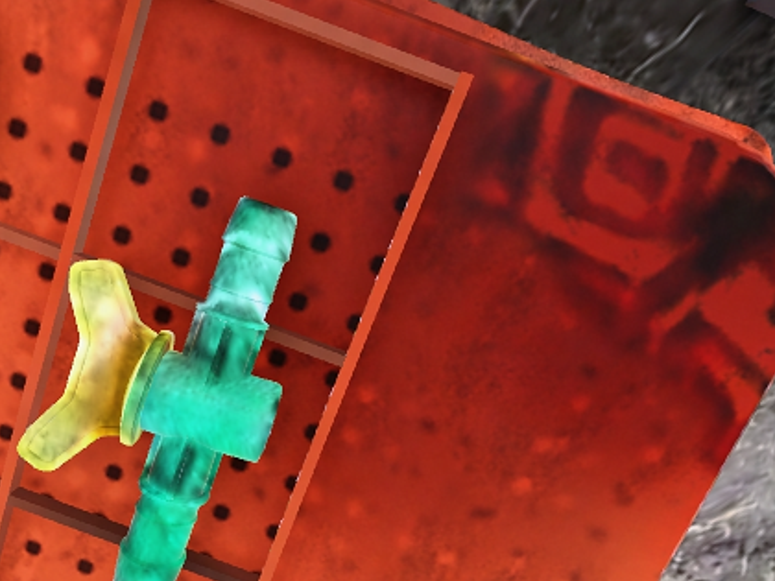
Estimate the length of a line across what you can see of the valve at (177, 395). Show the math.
Physical size ≈ 4.8 cm
Edges: (73, 364), (272, 424)
Size in pixels = √((272 - 73)² + (424 - 364)²) = 208 px
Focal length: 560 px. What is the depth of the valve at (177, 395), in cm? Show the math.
Depth = focal length · physical size / size in pixels = 560 · 4.8 / 208 = 12.9 cm
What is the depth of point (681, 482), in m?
0.148
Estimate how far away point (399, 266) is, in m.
0.141
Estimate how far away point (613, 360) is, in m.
0.143
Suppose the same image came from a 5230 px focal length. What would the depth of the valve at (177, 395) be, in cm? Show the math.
Depth = focal length · physical size / size in pixels = 5230 · 4.8 / 208 = 120.7 cm
